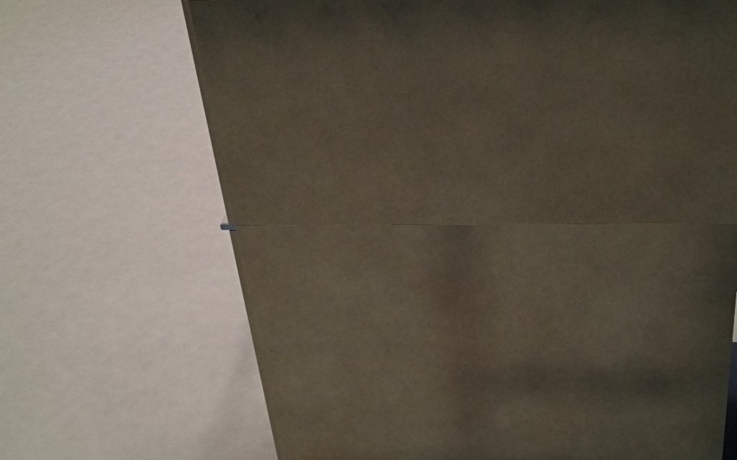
Between pixel [55, 377] and pixel [717, 139], the nearer to the camera turns out to be pixel [717, 139].
Between pixel [449, 148] and pixel [499, 427], the distance is 0.4 meters.
The depth at pixel [458, 99] is 1.3 meters.
Pixel [237, 108] appears at a camera distance of 1.4 meters.
Pixel [697, 235] and pixel [499, 427] differ in depth, and the closer of them is pixel [697, 235].
The distance from the camera to pixel [449, 148] is 1.4 meters.
